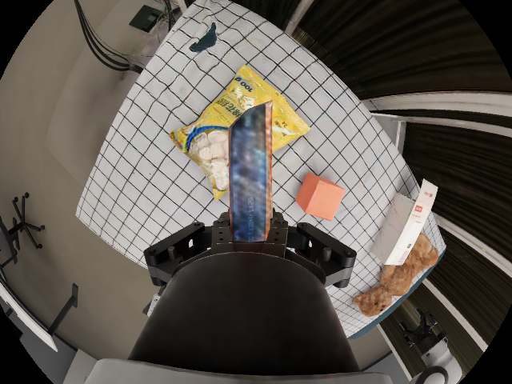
finger-to-red-orange cube at column 325, row 197 gap ... 22.4 centimeters
